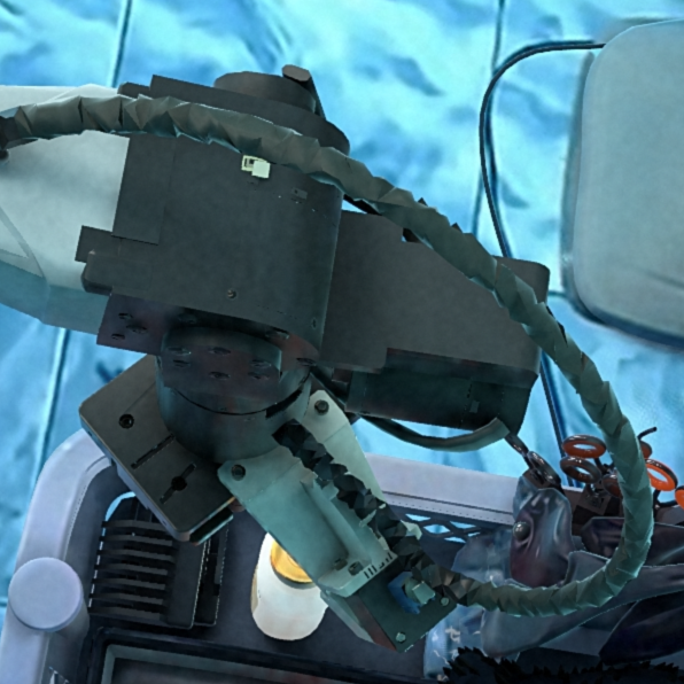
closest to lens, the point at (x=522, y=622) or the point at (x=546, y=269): the point at (x=546, y=269)
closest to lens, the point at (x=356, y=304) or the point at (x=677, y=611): the point at (x=356, y=304)
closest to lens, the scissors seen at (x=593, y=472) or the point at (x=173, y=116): the point at (x=173, y=116)
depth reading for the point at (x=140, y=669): 91.9 cm
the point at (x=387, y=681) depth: 89.8 cm
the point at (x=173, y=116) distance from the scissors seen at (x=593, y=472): 42.3 cm
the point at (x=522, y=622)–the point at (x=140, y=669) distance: 22.3 cm
